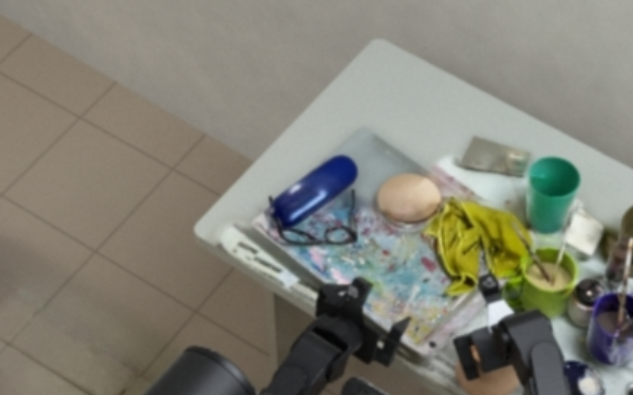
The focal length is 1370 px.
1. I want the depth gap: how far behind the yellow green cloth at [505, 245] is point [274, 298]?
0.41 m
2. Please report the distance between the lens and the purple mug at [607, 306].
2.18 m
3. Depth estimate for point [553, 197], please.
2.25 m
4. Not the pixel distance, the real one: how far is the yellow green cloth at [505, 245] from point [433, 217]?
0.14 m
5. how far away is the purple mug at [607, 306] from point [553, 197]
0.20 m
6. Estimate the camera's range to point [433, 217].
2.34 m
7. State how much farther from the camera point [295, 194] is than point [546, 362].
0.42 m
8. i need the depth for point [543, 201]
2.27 m
